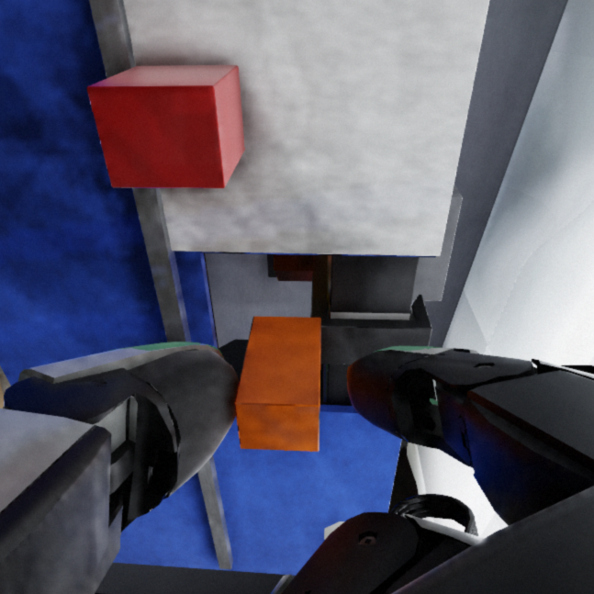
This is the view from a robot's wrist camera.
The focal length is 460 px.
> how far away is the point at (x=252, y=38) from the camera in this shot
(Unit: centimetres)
roughly 8.5 cm
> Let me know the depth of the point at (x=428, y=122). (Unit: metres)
roughly 0.091 m
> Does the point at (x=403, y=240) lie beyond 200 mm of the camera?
no
